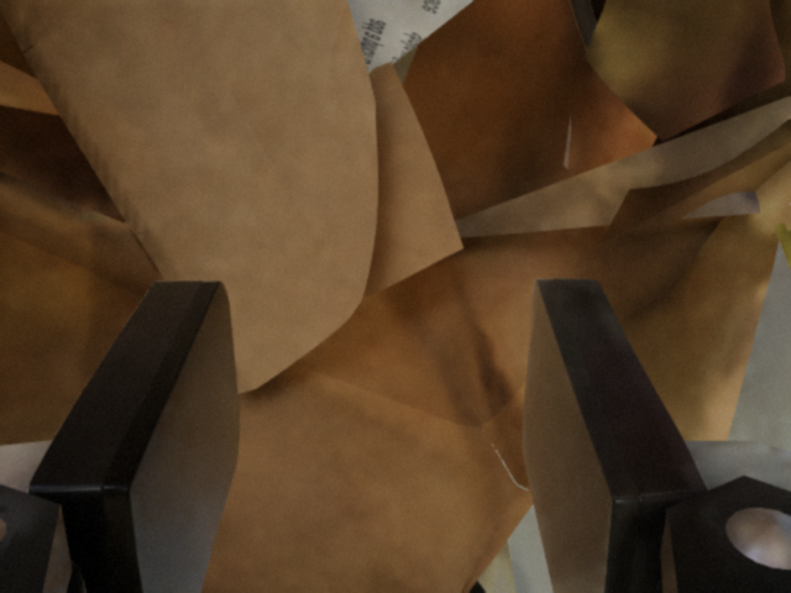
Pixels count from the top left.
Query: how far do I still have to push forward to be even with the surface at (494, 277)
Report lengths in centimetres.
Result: around 20.5 centimetres
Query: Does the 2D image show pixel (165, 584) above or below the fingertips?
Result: below
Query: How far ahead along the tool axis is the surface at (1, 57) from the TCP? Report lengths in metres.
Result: around 0.290 metres
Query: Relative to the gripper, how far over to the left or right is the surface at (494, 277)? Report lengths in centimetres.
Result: 3.7 centimetres right
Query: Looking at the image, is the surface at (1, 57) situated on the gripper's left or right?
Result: left
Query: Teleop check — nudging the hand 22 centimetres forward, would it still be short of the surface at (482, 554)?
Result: no
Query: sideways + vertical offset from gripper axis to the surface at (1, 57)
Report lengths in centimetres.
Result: 16.1 centimetres left, 1.8 centimetres down
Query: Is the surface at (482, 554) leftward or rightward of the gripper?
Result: right
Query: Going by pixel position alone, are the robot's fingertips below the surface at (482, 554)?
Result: no
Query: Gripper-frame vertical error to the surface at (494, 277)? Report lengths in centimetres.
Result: 8.0 centimetres down
